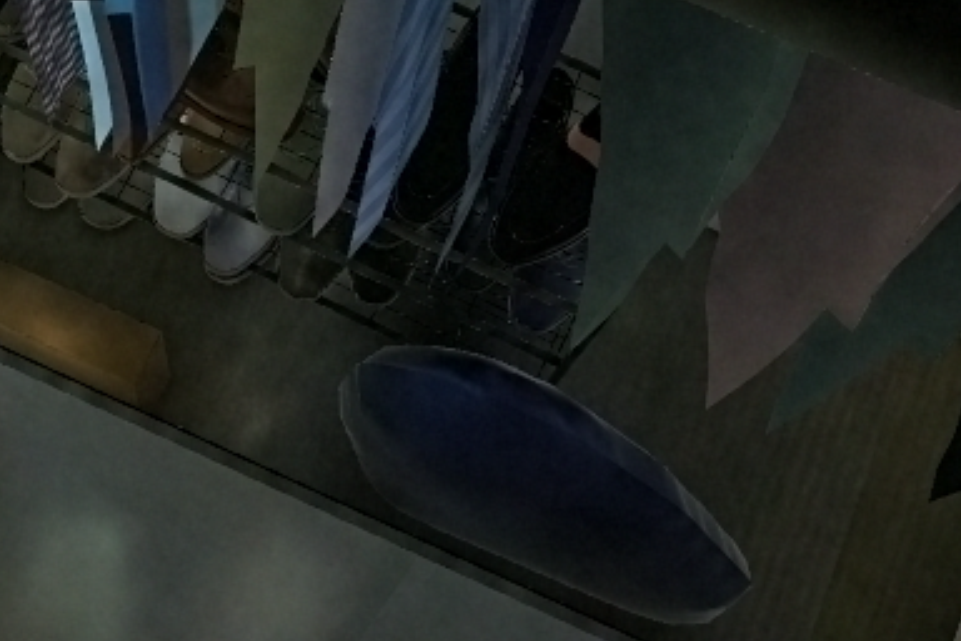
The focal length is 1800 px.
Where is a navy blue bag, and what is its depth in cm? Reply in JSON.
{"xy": [636, 552], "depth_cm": 209.0}
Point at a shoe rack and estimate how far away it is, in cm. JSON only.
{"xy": [456, 314], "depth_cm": 224.2}
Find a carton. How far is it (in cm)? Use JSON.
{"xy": [51, 319], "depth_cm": 232.9}
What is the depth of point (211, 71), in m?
2.042
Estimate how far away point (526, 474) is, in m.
1.991
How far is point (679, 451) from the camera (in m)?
2.508
